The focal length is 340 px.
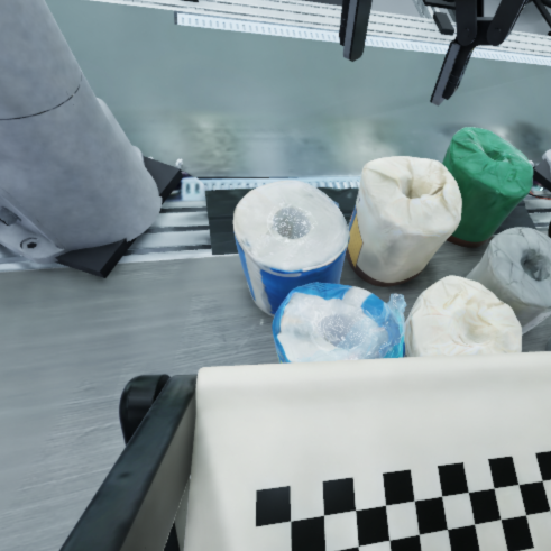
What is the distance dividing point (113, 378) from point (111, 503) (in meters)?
0.325

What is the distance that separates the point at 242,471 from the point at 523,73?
97.5 centimetres

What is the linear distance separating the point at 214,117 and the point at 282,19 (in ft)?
1.049

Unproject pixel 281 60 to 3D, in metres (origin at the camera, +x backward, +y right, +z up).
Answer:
(-0.700, 0.047, 0.365)

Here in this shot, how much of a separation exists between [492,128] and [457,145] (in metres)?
0.304

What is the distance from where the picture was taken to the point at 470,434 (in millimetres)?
123

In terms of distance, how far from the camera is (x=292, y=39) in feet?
2.413

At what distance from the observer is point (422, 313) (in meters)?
0.280

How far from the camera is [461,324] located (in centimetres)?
28.0

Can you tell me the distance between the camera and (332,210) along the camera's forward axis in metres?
0.365

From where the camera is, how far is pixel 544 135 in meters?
0.596

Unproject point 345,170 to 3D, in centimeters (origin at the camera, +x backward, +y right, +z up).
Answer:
(-55.3, 12.9, 15.6)

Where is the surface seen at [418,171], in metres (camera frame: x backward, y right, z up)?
(-0.374, 0.171, 0.115)

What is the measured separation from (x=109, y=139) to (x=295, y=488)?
1.302 ft

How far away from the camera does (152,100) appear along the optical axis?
63.6cm

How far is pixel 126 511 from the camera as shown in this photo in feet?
0.299

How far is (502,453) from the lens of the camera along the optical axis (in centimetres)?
11.7
